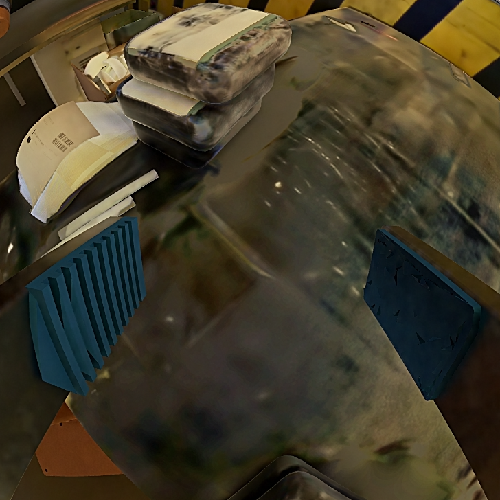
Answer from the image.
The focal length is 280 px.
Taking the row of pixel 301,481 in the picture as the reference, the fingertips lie above it.
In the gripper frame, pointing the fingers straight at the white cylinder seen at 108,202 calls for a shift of 183 millimetres to the left and 34 millimetres down.
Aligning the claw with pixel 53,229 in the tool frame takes 270 millimetres to the left and 64 millimetres down.
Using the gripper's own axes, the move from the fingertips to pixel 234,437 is 20 millimetres to the left, 233 millimetres down and 77 millimetres forward.
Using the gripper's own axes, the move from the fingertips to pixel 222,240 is 36 millimetres to the left, 77 millimetres down and 225 millimetres forward.
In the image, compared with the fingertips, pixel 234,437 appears lower.
